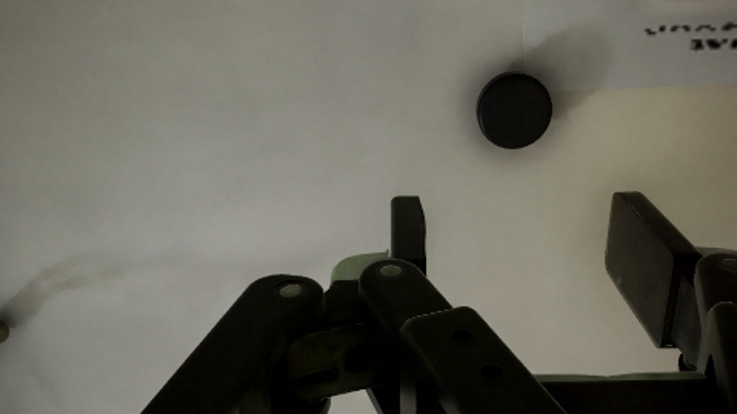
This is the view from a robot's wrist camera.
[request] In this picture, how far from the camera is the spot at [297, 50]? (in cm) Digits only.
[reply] 19.1
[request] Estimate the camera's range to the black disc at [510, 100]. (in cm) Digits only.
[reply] 18.7
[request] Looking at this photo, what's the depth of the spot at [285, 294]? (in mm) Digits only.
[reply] 115
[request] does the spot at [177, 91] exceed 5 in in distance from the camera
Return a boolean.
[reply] true
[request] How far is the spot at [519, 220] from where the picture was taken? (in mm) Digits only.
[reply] 211
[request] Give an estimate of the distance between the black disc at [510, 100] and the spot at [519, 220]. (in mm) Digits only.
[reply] 42
